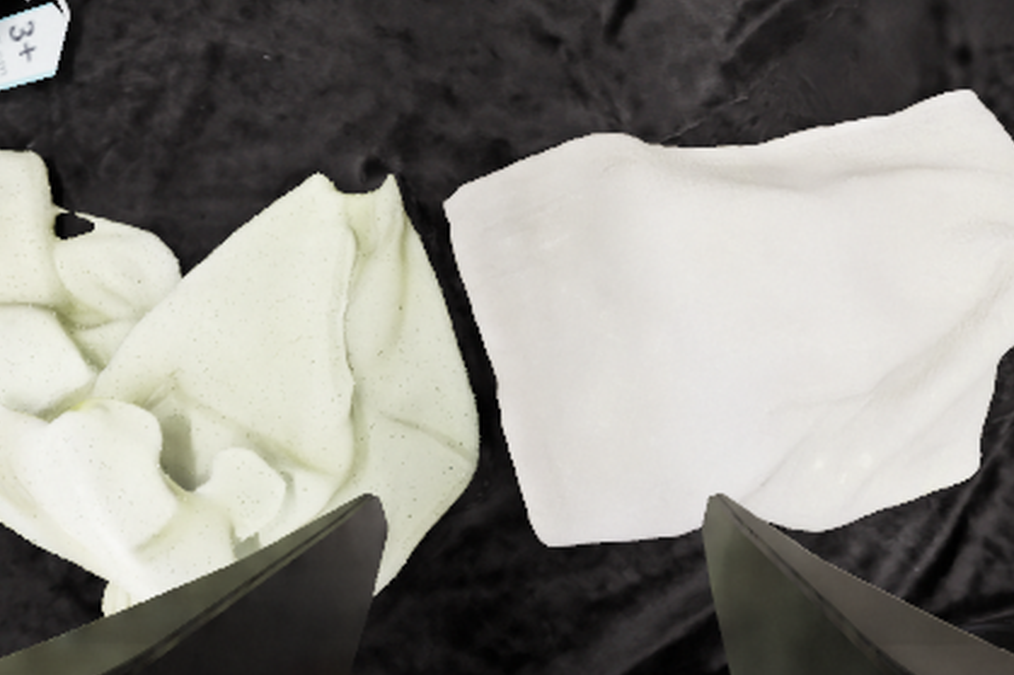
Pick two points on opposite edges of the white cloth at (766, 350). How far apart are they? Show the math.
Real span ≈ 17.5 cm
Opposite edges: (742, 147), (787, 527)
Span in the image = √((787 - 742)² + (527 - 147)²) = 383 px
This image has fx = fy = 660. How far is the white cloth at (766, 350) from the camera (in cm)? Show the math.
Depth = focal length · real span / span in the image = 660 · 17.5 / 383 = 30.2 cm
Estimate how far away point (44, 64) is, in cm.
30.4
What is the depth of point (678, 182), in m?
0.29
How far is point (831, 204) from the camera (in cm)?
28.6
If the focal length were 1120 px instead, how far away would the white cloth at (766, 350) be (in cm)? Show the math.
Depth = focal length · real span / span in the image = 1120 · 17.5 / 383 = 51.2 cm
